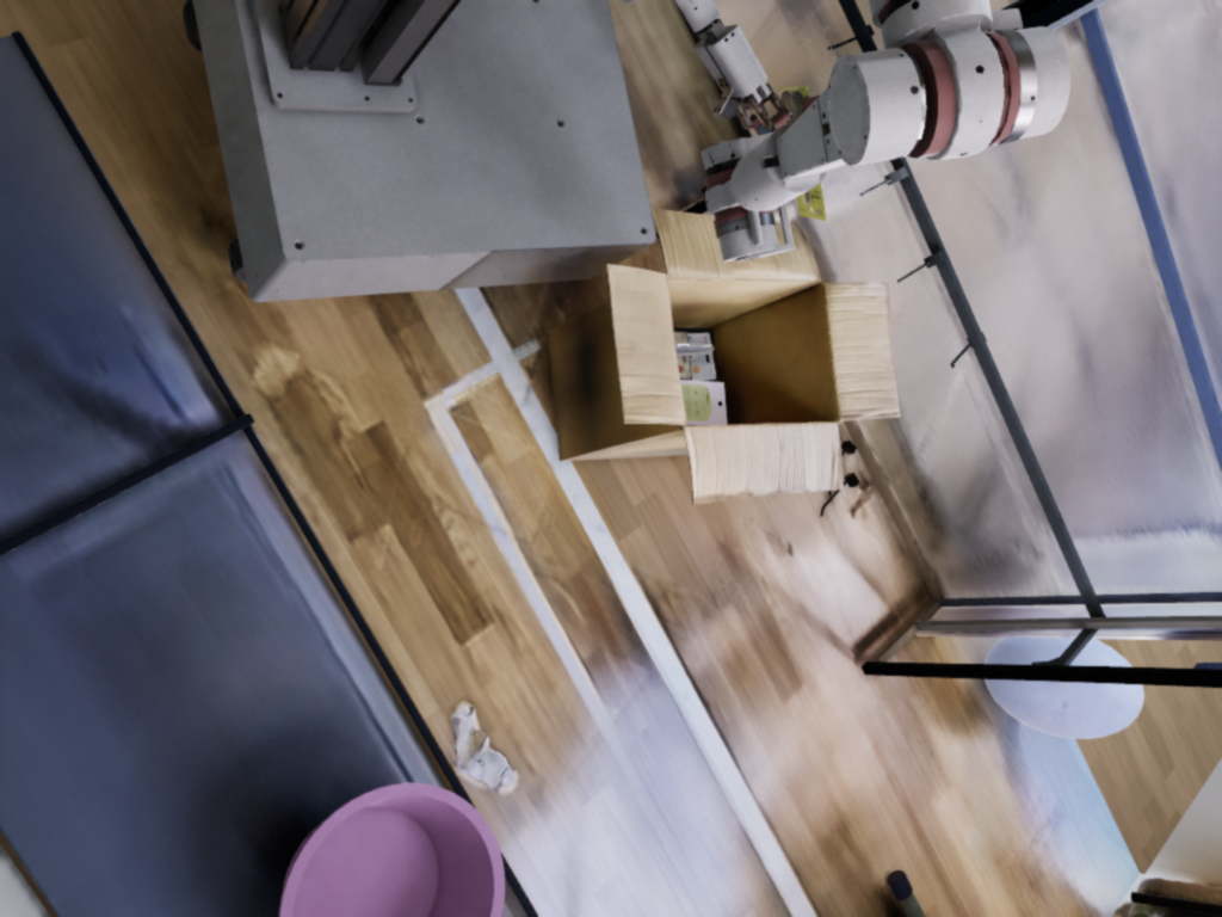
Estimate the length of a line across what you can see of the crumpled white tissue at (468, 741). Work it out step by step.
Physical size ~ 14.8 cm
Endpoints: (452, 714), (496, 788)
Size in pixels = sqrt((496 - 452)**2 + (788 - 714)**2) = 86 px
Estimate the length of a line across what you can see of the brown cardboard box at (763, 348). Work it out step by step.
Physical size ~ 59.5 cm
Endpoints: (551, 367), (891, 338)
Size in pixels = sqrt((891 - 551)**2 + (367 - 338)**2) = 341 px
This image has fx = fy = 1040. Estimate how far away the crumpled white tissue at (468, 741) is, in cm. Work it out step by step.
Distance = focal length * physical size / size in pixels = 1040 * 14.8 / 86 = 179.0 cm
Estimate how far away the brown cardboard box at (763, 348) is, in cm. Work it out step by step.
Distance = focal length * physical size / size in pixels = 1040 * 59.5 / 341 = 181.5 cm
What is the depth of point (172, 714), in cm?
140.9
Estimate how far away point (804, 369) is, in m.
1.796
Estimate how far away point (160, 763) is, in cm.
139.3
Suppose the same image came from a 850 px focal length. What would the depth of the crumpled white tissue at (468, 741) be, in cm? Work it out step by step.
Distance = focal length * physical size / size in pixels = 850 * 14.8 / 86 = 146.3 cm
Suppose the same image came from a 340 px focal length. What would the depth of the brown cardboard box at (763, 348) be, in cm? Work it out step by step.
Distance = focal length * physical size / size in pixels = 340 * 59.5 / 341 = 59.3 cm
